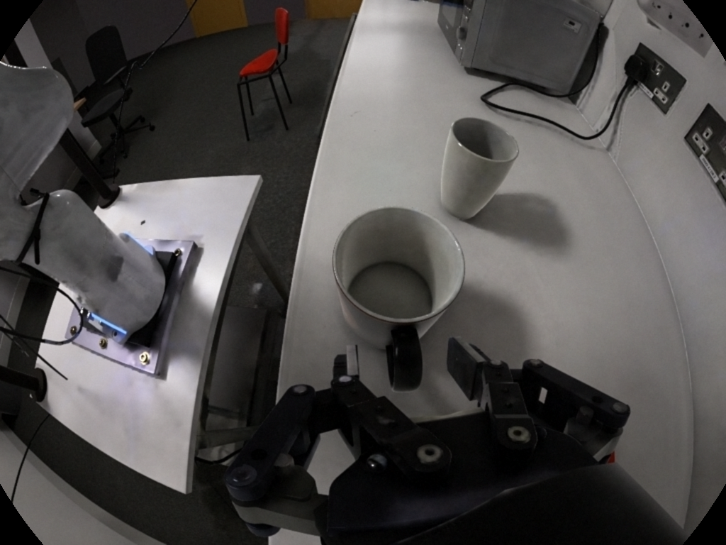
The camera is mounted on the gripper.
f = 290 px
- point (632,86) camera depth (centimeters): 30.2
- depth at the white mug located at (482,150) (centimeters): 28.3
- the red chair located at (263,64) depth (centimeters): 141.6
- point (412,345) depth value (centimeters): 17.3
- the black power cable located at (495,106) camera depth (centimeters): 42.2
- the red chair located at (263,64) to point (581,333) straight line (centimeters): 200.0
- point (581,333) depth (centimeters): 25.6
